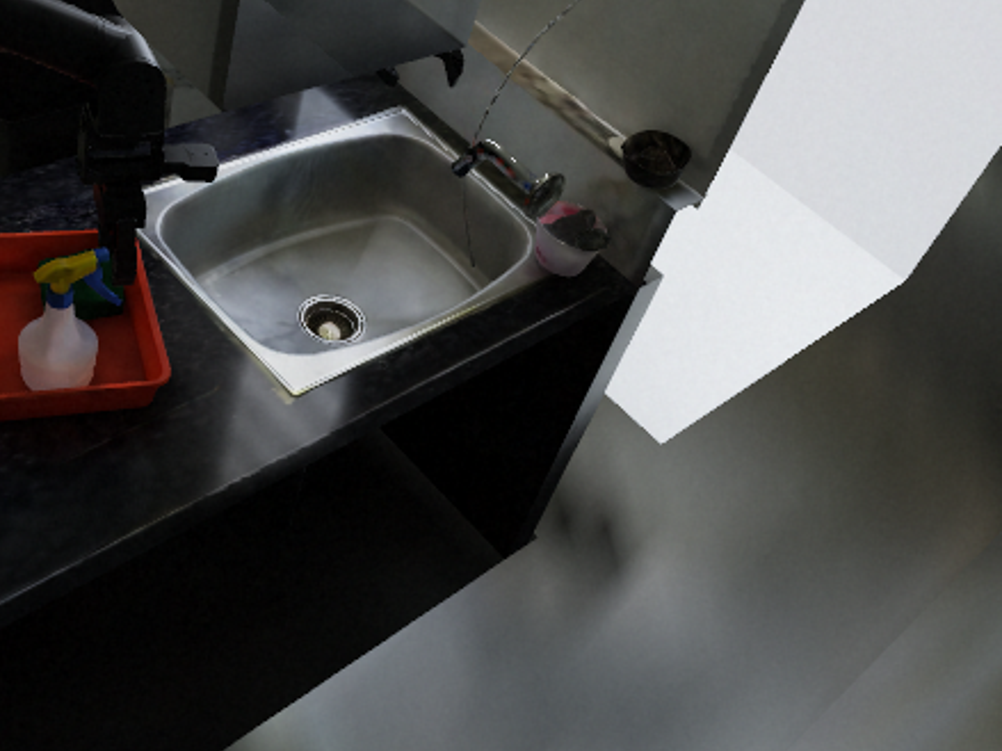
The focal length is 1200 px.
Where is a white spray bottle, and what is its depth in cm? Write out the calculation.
Pixel: (53, 348)
Opposite edges: (18, 345), (97, 345)
Span in pixels = 97 - 18 = 79 px
Actual span ≈ 9.4 cm
Distance from the camera = focal length × actual span / span in pixels = 1200 × 9.4 / 79 = 142.8 cm
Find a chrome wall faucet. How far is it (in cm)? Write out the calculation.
Pixel: (546, 197)
Opposite edges: (485, 139), (553, 205)
Span in pixels = √((553 - 485)² + (205 - 139)²) = 95 px
Actual span ≈ 12.6 cm
Distance from the camera = focal length × actual span / span in pixels = 1200 × 12.6 / 95 = 159.2 cm
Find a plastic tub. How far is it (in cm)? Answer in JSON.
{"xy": [567, 261], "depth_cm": 189.1}
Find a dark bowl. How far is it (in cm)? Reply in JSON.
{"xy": [649, 149], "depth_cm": 185.9}
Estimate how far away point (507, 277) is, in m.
1.90
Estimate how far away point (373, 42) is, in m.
1.13
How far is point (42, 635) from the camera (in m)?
2.15
